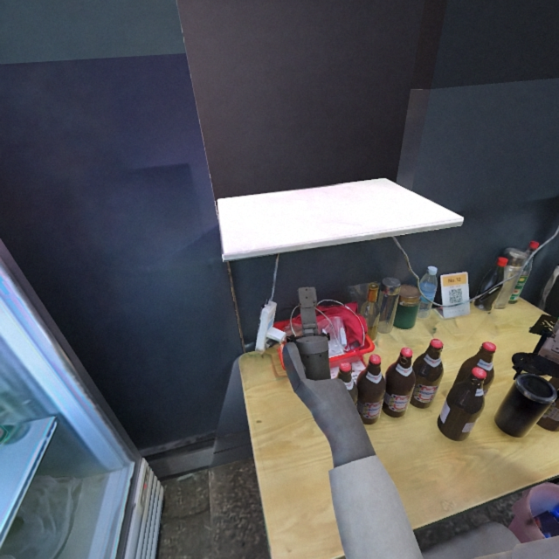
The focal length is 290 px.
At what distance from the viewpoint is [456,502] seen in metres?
0.651

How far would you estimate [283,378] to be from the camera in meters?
0.953

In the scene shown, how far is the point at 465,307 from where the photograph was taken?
3.732ft

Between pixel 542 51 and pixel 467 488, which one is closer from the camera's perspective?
pixel 467 488

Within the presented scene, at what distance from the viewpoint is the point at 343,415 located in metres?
0.429

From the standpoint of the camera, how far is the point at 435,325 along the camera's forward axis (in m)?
1.108

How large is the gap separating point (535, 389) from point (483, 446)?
0.197 meters

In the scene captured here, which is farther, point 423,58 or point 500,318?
point 500,318

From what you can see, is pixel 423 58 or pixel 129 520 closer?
pixel 423 58

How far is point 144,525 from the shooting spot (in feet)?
3.302

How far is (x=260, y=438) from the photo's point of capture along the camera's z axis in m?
0.796

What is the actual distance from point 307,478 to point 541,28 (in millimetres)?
1262

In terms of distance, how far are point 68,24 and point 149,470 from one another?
1330 mm

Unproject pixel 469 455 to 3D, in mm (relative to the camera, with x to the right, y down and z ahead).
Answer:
(474, 439, 729)

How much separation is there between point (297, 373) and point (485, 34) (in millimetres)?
924

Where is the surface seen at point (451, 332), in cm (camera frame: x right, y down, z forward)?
(63.0, 19.4, 107.4)

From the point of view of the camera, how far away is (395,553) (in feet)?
1.077
